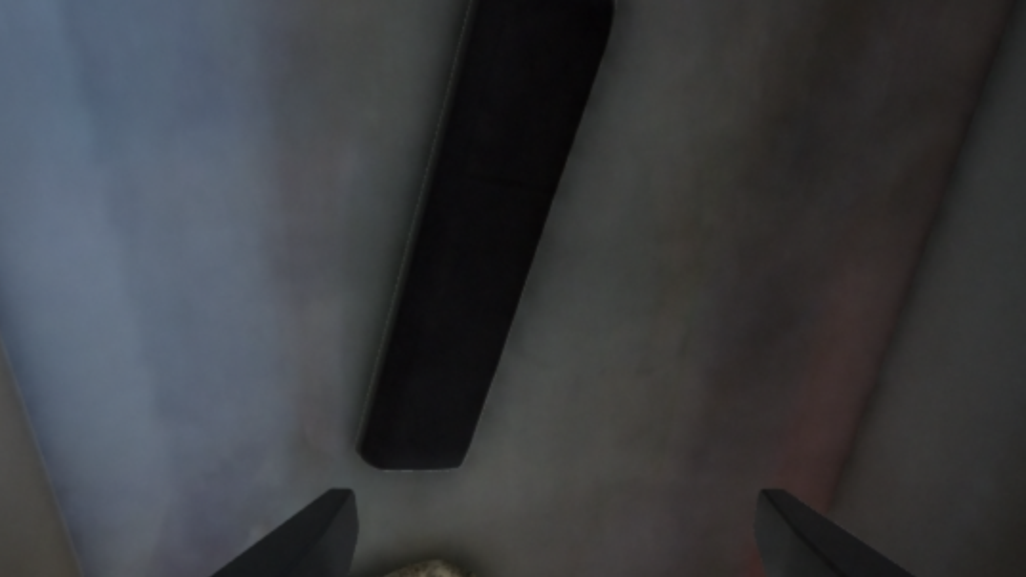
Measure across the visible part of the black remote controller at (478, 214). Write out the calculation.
True size ≈ 4.6 cm
Endpoints: (418, 199), (544, 231)
Size in the image = √((544 - 418)² + (231 - 199)²) = 130 px
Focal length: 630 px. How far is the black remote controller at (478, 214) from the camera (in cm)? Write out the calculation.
Depth = focal length × true size / size in the image = 630 × 4.6 / 130 = 22.3 cm
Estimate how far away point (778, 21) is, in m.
0.252
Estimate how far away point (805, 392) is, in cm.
36.3
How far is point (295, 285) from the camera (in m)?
0.232
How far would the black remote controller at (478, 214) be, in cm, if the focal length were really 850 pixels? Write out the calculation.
Depth = focal length × true size / size in the image = 850 × 4.6 / 130 = 30.1 cm
